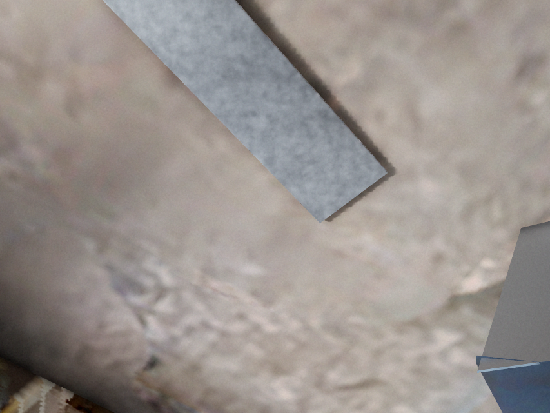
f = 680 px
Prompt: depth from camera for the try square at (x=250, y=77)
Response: About 7.1 inches from the camera.

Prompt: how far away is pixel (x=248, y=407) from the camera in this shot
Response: That's 9.3 inches.

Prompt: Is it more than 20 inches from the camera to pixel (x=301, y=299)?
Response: No.

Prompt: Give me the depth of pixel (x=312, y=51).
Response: 7.1 inches from the camera.

